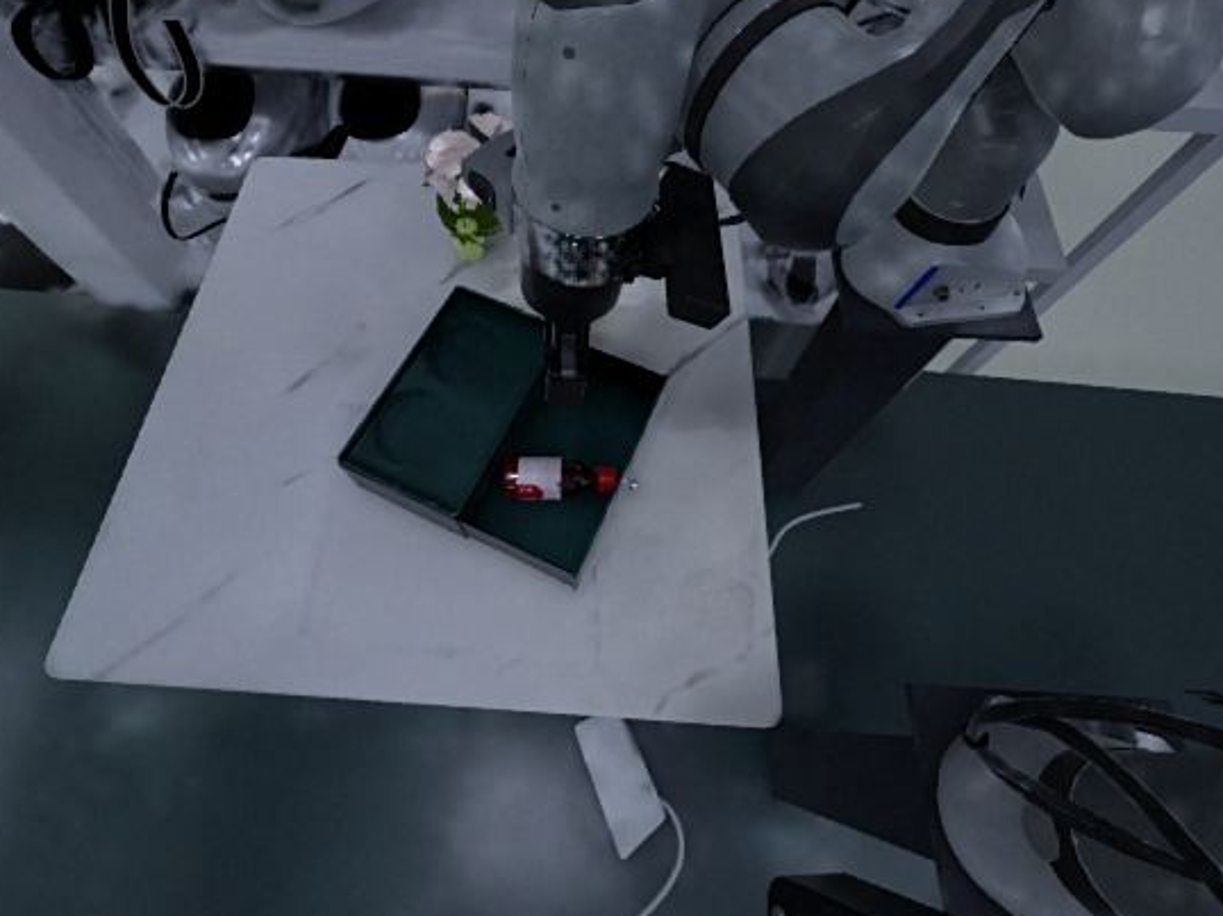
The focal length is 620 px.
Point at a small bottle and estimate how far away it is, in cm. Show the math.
Pixel: (521, 483)
Opposite edges: (505, 478), (597, 478)
Size in the image = 597 - 505 = 92 px
Physical size ~ 9.5 cm
Depth = focal length * physical size / size in the image = 620 * 9.5 / 92 = 64.0 cm
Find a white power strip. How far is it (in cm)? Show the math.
Pixel: (621, 789)
Opposite edges: (596, 791), (647, 773)
Size in the image = sqrt((647 - 596)**2 + (791 - 773)**2) = 54 px
Physical size ~ 10.0 cm
Depth = focal length * physical size / size in the image = 620 * 10.0 / 54 = 114.8 cm
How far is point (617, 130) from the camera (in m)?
0.285
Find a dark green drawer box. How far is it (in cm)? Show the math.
Pixel: (408, 442)
Opposite edges: (399, 506), (494, 297)
Size in the image = sqrt((494 - 399)**2 + (506 - 297)**2) = 230 px
Physical size ~ 25.3 cm
Depth = focal length * physical size / size in the image = 620 * 25.3 / 230 = 68.2 cm
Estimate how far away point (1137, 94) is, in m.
0.443
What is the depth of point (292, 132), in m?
1.347
